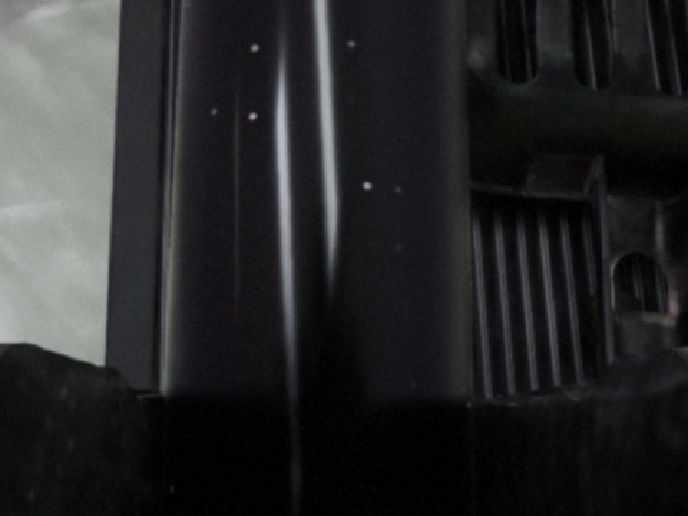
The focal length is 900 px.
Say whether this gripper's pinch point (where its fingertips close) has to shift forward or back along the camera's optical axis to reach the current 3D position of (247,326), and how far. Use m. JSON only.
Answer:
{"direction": "back", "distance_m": 0.018}

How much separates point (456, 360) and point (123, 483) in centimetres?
4.0

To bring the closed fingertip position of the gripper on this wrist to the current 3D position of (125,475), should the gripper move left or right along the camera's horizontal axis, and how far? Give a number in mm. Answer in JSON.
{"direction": "left", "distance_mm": 17}

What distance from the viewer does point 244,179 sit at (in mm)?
101

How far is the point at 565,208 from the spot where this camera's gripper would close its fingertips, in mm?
122

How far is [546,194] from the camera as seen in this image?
205 millimetres

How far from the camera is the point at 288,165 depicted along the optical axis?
0.327ft

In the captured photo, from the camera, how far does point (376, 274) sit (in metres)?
0.098

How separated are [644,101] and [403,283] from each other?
10.9cm

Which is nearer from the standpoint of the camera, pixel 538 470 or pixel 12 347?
pixel 12 347

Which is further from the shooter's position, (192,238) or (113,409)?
(192,238)

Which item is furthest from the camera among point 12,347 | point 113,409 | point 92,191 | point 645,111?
point 92,191

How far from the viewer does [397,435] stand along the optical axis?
0.096 m

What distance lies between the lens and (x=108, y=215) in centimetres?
27.9

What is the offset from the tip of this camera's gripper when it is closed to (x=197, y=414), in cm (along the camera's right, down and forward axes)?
(-1.3, 0.1, -1.7)

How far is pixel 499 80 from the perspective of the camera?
18.6 centimetres

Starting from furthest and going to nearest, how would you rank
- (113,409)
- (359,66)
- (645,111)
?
(645,111) > (359,66) > (113,409)

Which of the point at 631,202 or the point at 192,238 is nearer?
the point at 192,238

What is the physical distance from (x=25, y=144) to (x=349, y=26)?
0.209 metres

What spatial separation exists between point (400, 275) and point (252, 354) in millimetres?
18

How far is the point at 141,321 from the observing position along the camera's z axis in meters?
0.207

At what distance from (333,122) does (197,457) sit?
40 mm

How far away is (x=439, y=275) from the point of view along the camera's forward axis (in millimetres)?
103

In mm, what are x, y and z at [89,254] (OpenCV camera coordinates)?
(-79, -1, 276)

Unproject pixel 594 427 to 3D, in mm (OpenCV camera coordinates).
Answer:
(19, 13, 68)

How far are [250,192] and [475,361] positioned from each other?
121mm

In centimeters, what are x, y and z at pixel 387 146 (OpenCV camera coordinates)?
(0.5, -1.3, 10.2)
